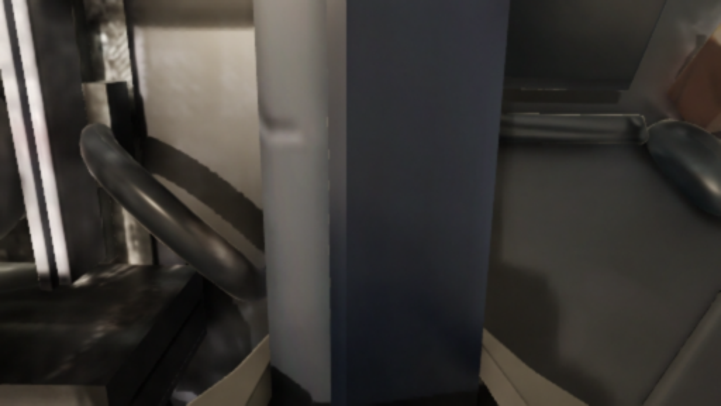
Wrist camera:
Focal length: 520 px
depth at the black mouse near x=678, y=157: 20.7 in
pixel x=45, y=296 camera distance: 10.0 in
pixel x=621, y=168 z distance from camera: 21.7 in
